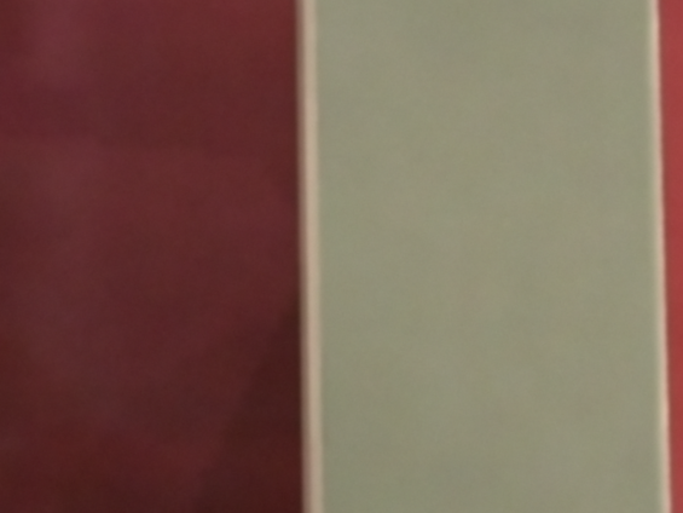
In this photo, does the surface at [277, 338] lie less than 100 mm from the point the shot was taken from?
no
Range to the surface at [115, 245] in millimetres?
261
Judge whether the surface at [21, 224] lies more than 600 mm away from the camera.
no
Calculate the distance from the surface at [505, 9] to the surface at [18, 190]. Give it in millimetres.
194
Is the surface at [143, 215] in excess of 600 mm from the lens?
no
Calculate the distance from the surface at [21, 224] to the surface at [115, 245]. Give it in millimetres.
18
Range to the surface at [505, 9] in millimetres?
74
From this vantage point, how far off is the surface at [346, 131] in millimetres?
75
